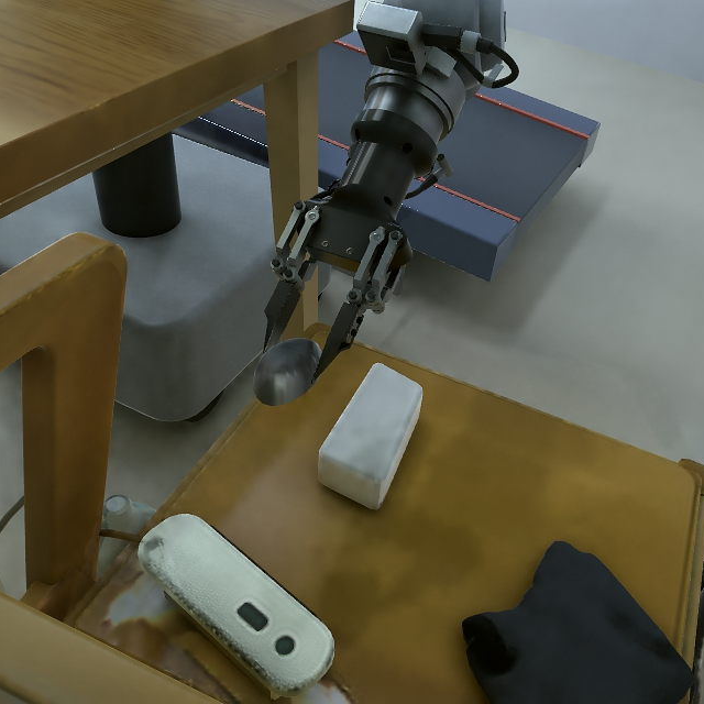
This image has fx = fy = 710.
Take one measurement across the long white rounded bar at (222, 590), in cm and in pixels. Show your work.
Real size ≈ 6.5 cm
Endpoints: (192, 623), (252, 560)
Apparent size = √((252 - 192)² + (623 - 560)²) = 87 px
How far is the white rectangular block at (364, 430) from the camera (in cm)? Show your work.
Real size ≈ 6.9 cm
Endpoints: (340, 418), (404, 450)
Apparent size = √((404 - 340)² + (450 - 418)²) = 72 px
Distance = focal length × real size / apparent size = 710 × 6.9 / 72 = 68.0 cm
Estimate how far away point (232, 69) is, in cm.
59.3
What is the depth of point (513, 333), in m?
1.539
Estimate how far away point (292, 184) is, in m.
0.830
